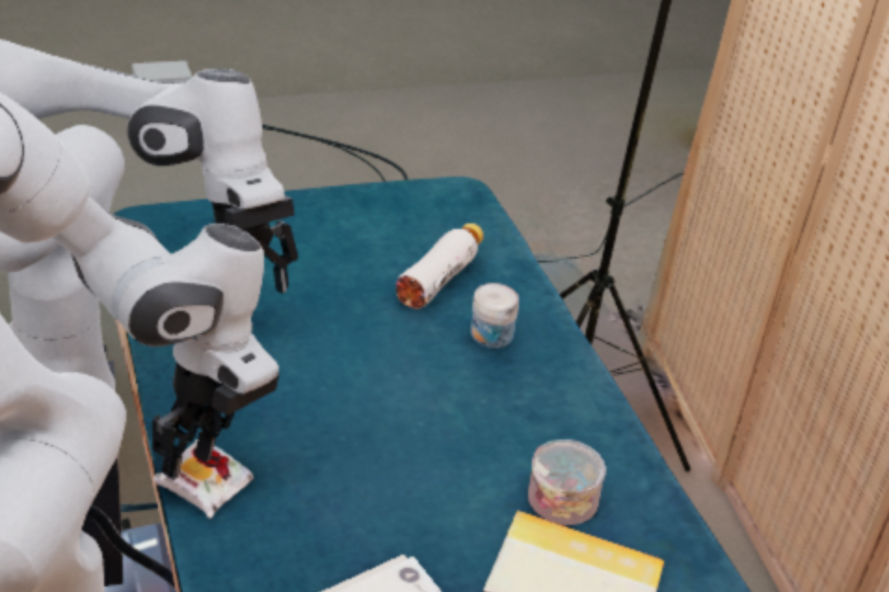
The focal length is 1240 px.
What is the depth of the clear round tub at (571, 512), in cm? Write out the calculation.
True size ≈ 9.7 cm
Edges: (528, 494), (596, 507)
Size in pixels = √((596 − 528)² + (507 − 494)²) = 69 px
Distance from the camera = focal length × true size / size in pixels = 1240 × 9.7 / 69 = 174.3 cm
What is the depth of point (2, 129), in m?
1.09
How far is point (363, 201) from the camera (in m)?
2.30
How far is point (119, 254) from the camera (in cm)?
145.2
